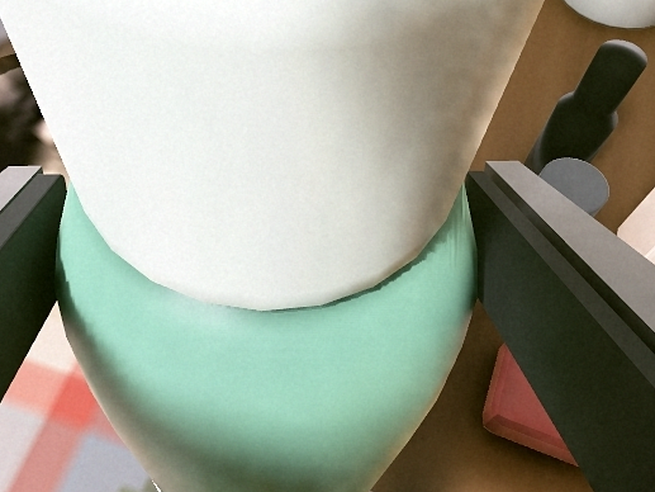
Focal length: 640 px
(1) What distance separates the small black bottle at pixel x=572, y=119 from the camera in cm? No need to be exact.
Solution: The small black bottle at pixel x=572, y=119 lies at roughly 31 cm from the camera.
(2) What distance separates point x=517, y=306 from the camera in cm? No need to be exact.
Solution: Point x=517, y=306 lies at roughly 6 cm from the camera.
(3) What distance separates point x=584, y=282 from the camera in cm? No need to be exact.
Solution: Point x=584, y=282 lies at roughly 6 cm from the camera.
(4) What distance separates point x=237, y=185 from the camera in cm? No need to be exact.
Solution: Point x=237, y=185 lies at roughly 3 cm from the camera.
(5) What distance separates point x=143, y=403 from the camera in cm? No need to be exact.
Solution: Point x=143, y=403 lies at roughly 6 cm from the camera.
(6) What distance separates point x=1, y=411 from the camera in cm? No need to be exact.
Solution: Point x=1, y=411 lies at roughly 32 cm from the camera.
